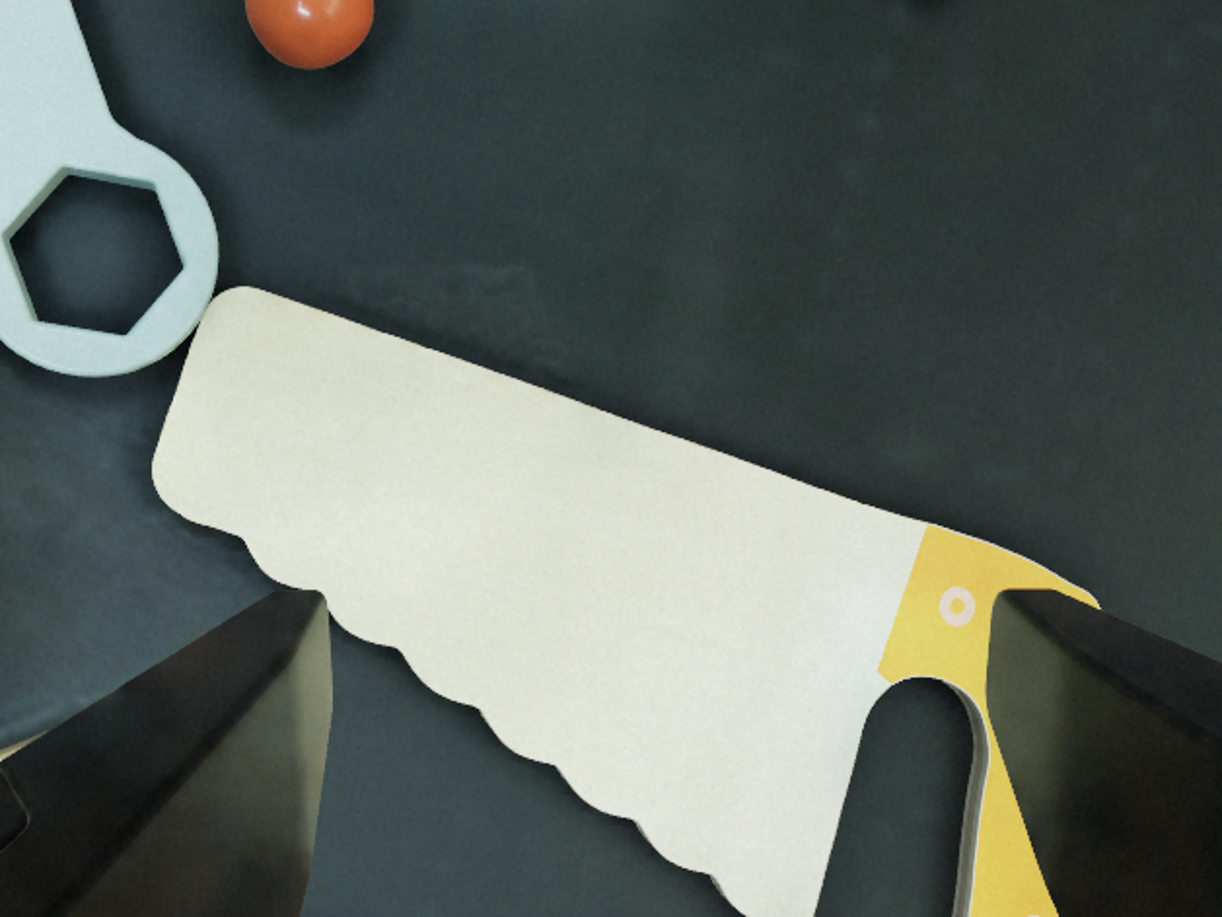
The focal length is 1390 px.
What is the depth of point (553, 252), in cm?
23.4
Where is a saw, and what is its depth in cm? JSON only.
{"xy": [752, 612], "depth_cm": 22.9}
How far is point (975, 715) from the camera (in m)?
0.237
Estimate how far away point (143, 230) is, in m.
0.222
